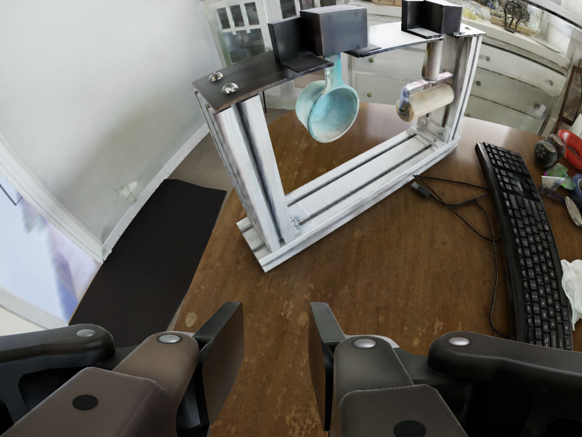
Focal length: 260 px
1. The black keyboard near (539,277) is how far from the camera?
Roughly 27.5 centimetres.
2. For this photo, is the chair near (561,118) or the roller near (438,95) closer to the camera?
The roller, it seems.
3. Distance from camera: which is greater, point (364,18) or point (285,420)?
Point (285,420) is farther.
